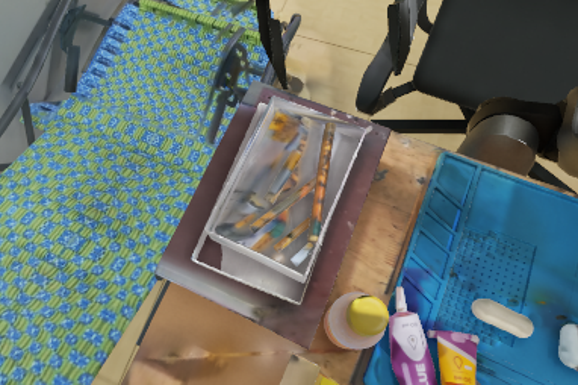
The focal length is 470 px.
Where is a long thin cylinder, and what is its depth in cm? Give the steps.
Location: (329, 135)
Edge pixels: (312, 243), (330, 122)
Apparent span = √((330 - 312)² + (243 - 122)²) = 122 px
Actual span ≈ 12.9 cm
Distance = focal length × actual span / apparent span = 470 × 12.9 / 122 = 49.7 cm
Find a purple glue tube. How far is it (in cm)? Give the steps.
Location: (401, 329)
Edge pixels: (390, 355), (428, 345)
Apparent span = √((428 - 390)² + (355 - 345)²) = 39 px
Actual span ≈ 4.1 cm
Distance = focal length × actual span / apparent span = 470 × 4.1 / 39 = 49.4 cm
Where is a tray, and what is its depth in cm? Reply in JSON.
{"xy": [271, 278], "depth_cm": 48.1}
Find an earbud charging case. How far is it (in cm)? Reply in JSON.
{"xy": [577, 349], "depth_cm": 48.2}
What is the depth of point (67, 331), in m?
0.860
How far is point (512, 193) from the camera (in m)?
0.572
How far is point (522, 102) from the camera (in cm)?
69.2
